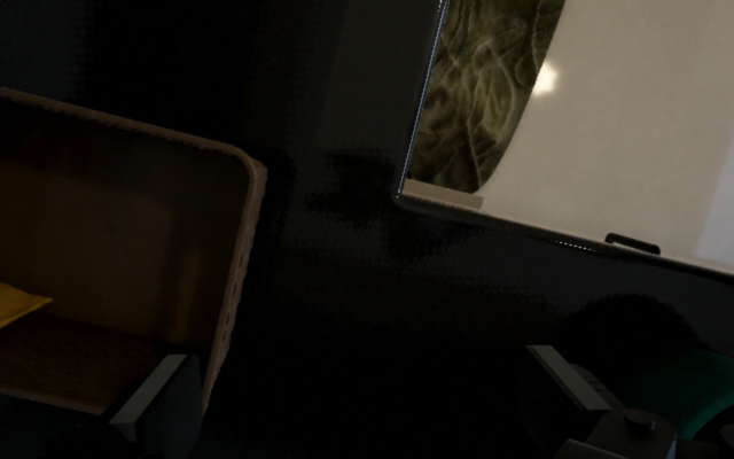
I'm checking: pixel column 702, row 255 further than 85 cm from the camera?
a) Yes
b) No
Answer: a
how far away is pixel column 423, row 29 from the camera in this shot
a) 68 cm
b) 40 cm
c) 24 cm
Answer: b
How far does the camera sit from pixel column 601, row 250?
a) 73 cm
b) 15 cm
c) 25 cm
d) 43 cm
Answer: d
